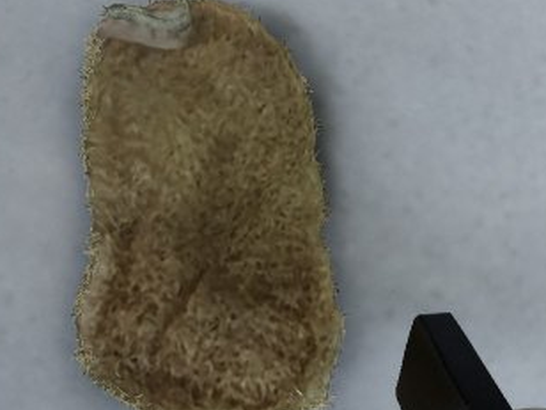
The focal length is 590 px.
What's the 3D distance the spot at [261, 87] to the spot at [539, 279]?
About 11.7 centimetres.
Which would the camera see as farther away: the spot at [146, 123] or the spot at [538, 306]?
The spot at [538, 306].
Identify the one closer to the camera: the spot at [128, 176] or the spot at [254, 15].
The spot at [128, 176].
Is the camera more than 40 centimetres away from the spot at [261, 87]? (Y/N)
N.
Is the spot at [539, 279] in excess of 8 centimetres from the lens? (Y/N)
Y.
